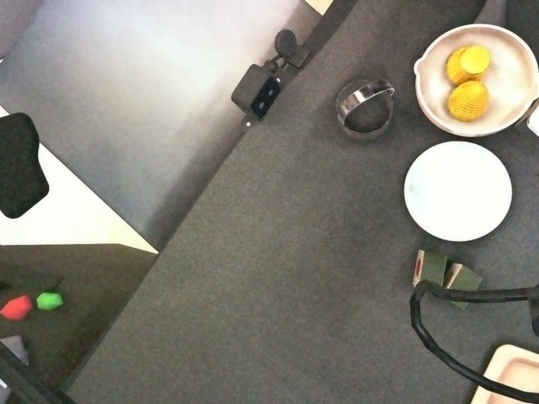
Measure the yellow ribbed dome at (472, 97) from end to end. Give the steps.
True size: about 4.4 cm
Edge pixels: (453, 117), (485, 85)
Size in the image = sqrt((485 - 453)^2 + (117 - 85)^2) = 45 px
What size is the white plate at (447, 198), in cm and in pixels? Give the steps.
True size: about 10.2 cm
Edge pixels: (404, 191), (511, 191)
Size in the image = 511 - 404 = 107 px
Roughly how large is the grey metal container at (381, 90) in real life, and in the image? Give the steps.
True size: about 6.2 cm
Edge pixels: (364, 79), (364, 140)
Size in the image = 140 - 79 = 61 px
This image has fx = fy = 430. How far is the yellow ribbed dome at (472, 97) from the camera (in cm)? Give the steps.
Distance = focal length * true size / size in the image = 430 * 4.4 / 45 = 42.0 cm
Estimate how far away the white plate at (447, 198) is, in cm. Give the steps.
Distance = focal length * true size / size in the image = 430 * 10.2 / 107 = 41.0 cm
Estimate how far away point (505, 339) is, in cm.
42.1
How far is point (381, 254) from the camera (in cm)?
45.0
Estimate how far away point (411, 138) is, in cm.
45.5
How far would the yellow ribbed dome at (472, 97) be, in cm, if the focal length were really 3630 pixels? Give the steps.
Distance = focal length * true size / size in the image = 3630 * 4.4 / 45 = 354.9 cm
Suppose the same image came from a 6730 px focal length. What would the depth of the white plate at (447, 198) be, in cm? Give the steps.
Distance = focal length * true size / size in the image = 6730 * 10.2 / 107 = 641.6 cm
